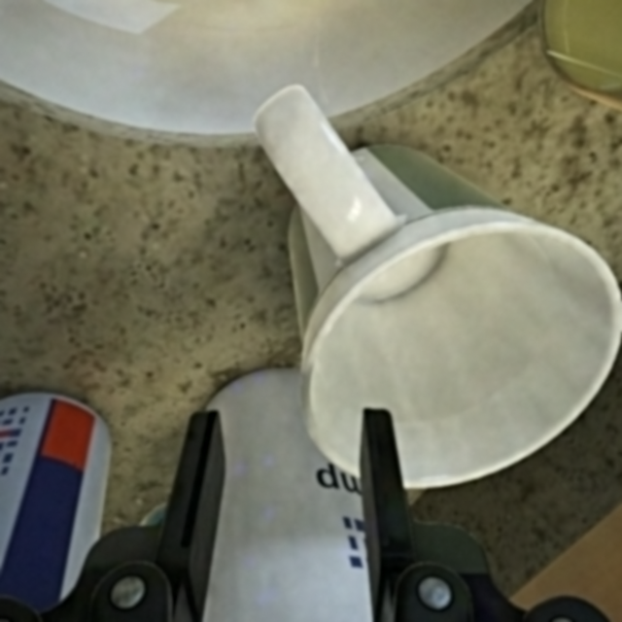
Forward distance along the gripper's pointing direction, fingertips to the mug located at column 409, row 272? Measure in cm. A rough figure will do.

Approximately 12 cm.

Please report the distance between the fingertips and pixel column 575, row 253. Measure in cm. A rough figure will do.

The gap is 9 cm.

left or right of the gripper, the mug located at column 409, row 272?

The mug located at column 409, row 272? right.

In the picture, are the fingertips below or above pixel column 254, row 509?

In the picture, the fingertips are above pixel column 254, row 509.

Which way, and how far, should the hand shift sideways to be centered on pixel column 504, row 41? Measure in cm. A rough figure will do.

8 cm right.

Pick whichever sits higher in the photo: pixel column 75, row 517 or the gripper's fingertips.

The gripper's fingertips are higher in the photo.

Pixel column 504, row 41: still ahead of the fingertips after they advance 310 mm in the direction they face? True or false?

false

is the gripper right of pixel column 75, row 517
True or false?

true

